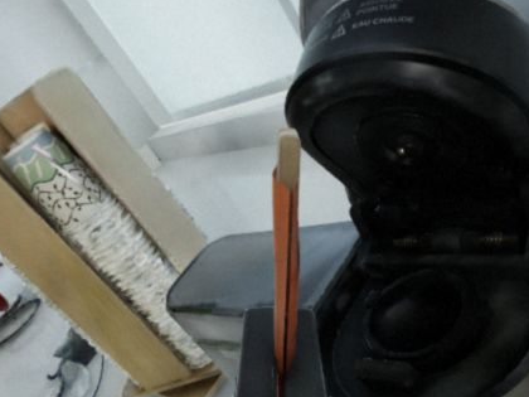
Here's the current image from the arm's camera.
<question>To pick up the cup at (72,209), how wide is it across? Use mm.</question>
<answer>71 millimeters</answer>
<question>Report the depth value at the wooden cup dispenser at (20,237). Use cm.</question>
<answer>62.2 centimeters</answer>
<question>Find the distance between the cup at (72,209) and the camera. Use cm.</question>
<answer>60.7 centimeters</answer>
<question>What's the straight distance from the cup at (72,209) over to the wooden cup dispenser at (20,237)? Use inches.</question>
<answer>3.1 inches</answer>
